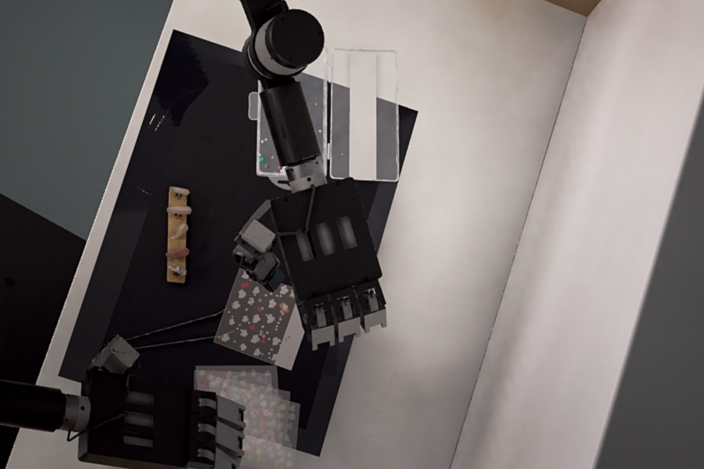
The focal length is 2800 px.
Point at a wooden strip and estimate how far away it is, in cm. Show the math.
Position in the image: (179, 265)
Endpoints: (174, 282), (181, 188)
Apparent span = √((181 - 174)² + (282 - 188)²) = 94 px
Real span ≈ 11.5 cm
Distance from the camera = focal length · real span / apparent span = 2800 · 11.5 / 94 = 342.6 cm
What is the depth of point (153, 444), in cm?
319.6
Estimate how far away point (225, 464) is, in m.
3.250
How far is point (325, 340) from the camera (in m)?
3.235
